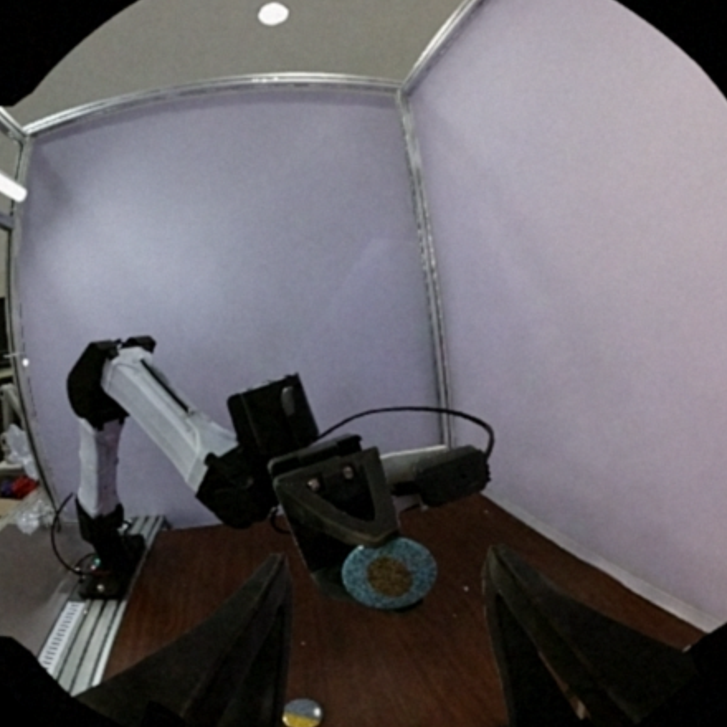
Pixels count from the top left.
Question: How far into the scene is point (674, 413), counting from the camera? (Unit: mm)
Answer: 291 millimeters, roughly.

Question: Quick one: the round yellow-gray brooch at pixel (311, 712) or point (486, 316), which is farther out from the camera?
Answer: I think point (486, 316).

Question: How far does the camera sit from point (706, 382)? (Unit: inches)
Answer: Depth: 9.7 inches.

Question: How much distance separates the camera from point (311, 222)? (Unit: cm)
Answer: I'd estimate 73.5 centimeters.

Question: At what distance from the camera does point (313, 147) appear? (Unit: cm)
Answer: About 71.5 centimeters.

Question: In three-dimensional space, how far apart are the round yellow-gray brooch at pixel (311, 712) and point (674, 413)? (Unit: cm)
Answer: Estimated: 52.6 centimeters.

